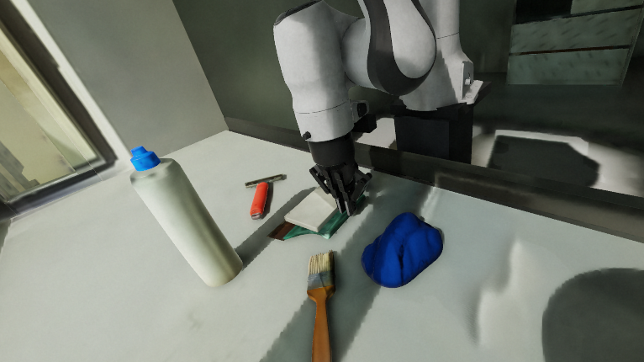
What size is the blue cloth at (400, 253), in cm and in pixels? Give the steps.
Actual size ≈ 12.2 cm
Endpoints: (373, 281), (429, 224)
Size in the image = √((429 - 373)² + (281 - 224)²) = 80 px
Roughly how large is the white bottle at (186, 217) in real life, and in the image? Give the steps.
Actual size ≈ 24.3 cm
Endpoints: (136, 147), (231, 280)
Size in the image = √((231 - 136)² + (280 - 147)²) = 163 px
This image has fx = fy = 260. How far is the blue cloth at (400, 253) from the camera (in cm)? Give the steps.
Distance from the camera = focal length × actual size / size in the image = 260 × 12.2 / 80 = 39.6 cm
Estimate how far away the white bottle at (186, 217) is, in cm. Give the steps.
Distance from the camera = focal length × actual size / size in the image = 260 × 24.3 / 163 = 38.8 cm
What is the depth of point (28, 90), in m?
0.788
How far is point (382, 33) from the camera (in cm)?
29.5
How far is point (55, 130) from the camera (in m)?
0.845
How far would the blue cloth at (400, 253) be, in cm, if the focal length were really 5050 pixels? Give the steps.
Distance from the camera = focal length × actual size / size in the image = 5050 × 12.2 / 80 = 770.1 cm
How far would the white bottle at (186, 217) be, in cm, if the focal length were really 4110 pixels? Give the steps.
Distance from the camera = focal length × actual size / size in the image = 4110 × 24.3 / 163 = 612.7 cm
